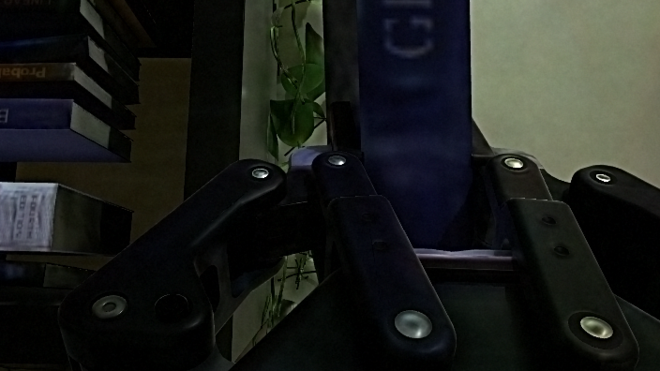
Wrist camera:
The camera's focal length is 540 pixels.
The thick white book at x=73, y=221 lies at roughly 0.426 meters from the camera.
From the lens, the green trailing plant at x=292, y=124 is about 0.589 meters away.
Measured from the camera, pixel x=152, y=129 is 0.792 meters away.
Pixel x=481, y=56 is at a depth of 0.831 meters.
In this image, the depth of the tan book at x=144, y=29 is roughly 0.569 meters.
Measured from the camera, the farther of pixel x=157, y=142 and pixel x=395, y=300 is pixel x=157, y=142.
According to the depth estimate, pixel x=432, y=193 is 0.137 meters from the camera.
